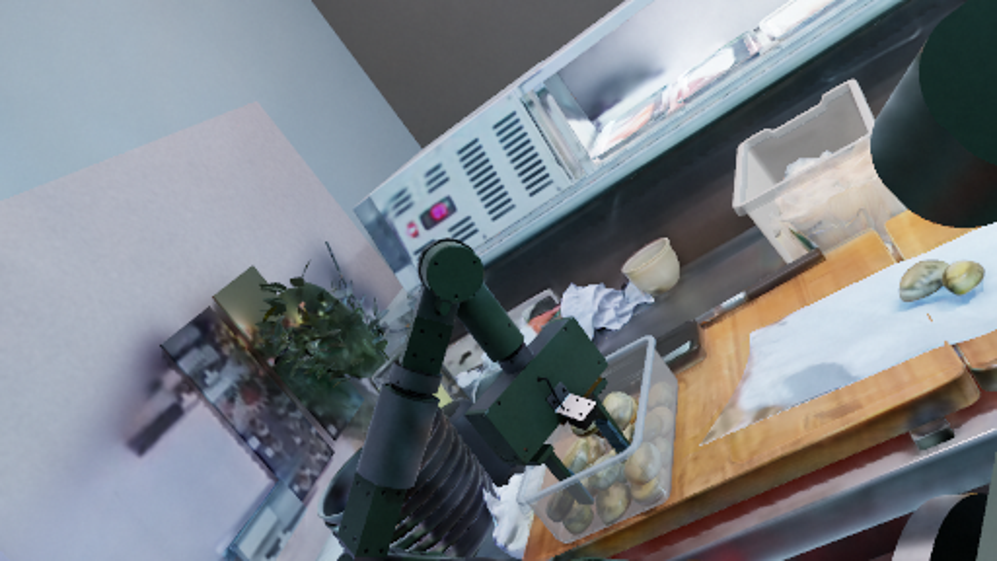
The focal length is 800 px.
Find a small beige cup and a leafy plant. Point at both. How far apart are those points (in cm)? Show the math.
Small beige cup: at (663, 273), depth ≈ 139.3 cm
Leafy plant: at (312, 332), depth ≈ 143.8 cm
Difference across the image ≈ 63.2 cm
Depth difference = 143.8 − 139.3 = 4.5 cm
Distance = √(difference across the image² + depth difference²) = √(63.2² + 4.5²) = 63.4 cm
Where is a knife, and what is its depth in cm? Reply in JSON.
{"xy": [738, 300], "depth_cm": 107.7}
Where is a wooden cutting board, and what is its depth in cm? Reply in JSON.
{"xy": [797, 443], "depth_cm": 75.6}
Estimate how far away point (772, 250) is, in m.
1.283
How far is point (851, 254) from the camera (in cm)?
100.4
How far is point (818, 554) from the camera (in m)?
0.801
